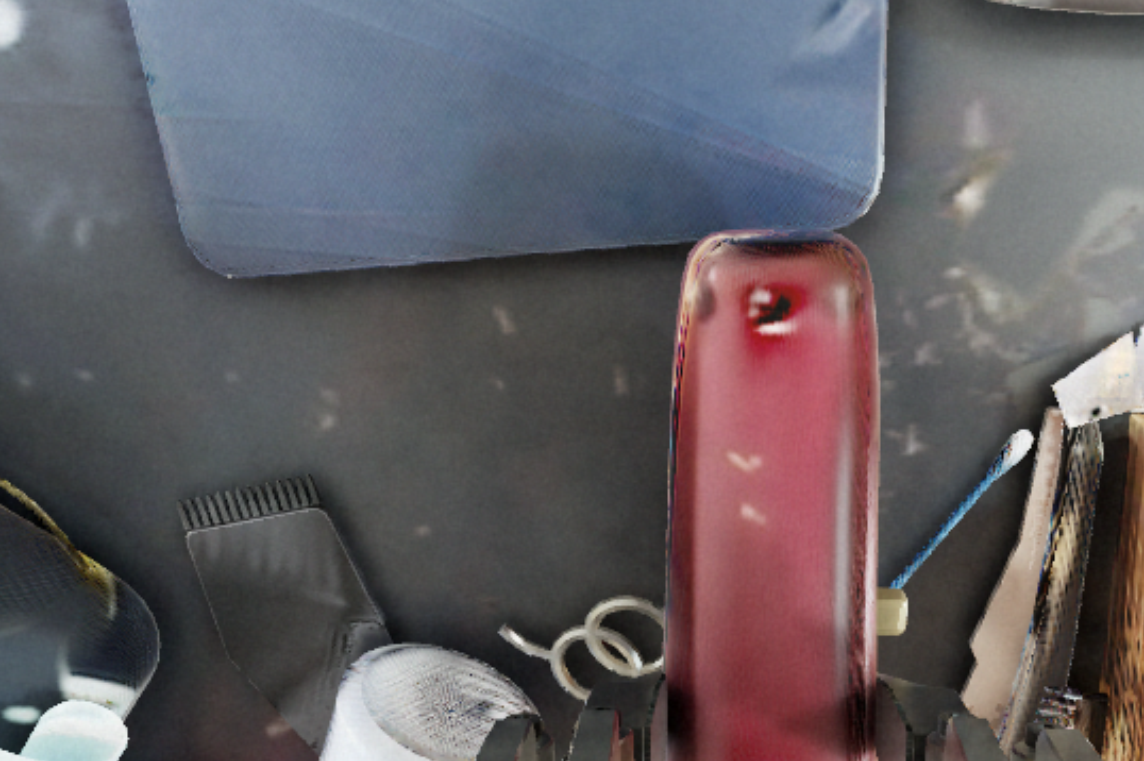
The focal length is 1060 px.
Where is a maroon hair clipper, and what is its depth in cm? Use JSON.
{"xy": [734, 696], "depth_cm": 20.9}
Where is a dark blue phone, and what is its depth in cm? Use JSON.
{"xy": [383, 28], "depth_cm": 22.5}
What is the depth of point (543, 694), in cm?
30.3
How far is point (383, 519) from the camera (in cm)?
28.3
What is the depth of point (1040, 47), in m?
0.23
